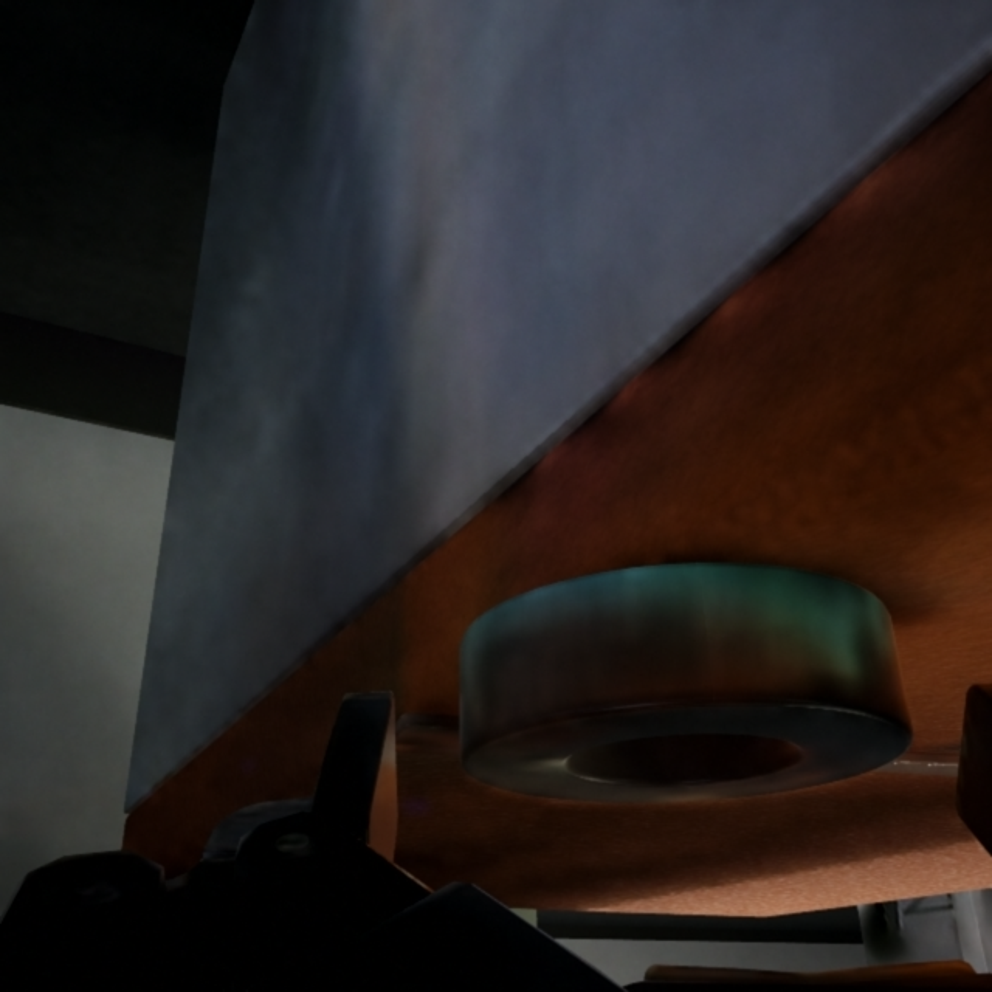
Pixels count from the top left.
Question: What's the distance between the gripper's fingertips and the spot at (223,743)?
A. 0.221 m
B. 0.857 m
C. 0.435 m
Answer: A.

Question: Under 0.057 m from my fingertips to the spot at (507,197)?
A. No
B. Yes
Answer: A.

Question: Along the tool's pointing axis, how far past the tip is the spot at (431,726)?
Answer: 0.028 m

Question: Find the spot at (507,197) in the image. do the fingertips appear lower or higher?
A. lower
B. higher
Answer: A.

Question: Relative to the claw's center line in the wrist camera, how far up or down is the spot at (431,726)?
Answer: Down 0.016 m

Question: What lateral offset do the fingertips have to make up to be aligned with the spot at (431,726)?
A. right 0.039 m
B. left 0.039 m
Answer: B.

